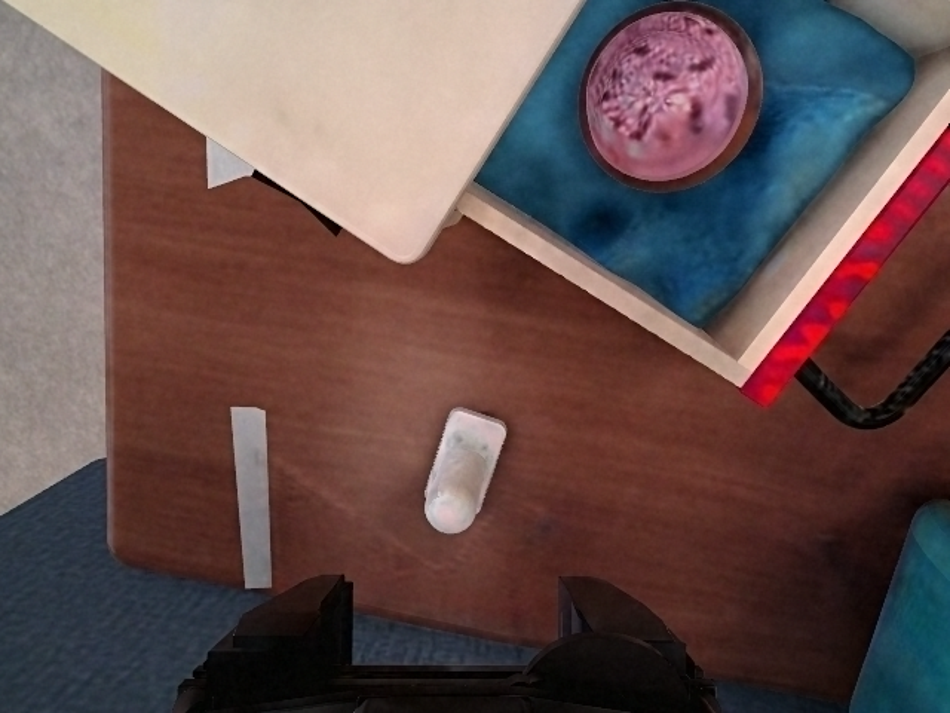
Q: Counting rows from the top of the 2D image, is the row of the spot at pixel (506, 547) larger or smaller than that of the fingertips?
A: Smaller
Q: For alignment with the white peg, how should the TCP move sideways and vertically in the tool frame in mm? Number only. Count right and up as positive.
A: [-5, 27]
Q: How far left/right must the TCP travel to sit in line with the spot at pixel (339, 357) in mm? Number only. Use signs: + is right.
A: -55
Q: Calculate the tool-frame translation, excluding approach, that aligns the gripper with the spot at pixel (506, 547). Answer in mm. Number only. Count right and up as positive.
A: [19, -14]
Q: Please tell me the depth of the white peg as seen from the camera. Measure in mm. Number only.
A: 262
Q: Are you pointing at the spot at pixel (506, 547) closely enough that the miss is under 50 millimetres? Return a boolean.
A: True
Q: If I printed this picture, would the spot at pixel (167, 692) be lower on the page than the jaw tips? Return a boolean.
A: True
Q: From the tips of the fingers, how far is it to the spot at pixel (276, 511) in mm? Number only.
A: 171
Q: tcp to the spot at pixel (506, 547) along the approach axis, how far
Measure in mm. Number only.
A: 137
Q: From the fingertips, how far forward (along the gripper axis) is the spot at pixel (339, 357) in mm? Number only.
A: 119
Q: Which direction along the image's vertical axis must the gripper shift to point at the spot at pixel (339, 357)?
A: up
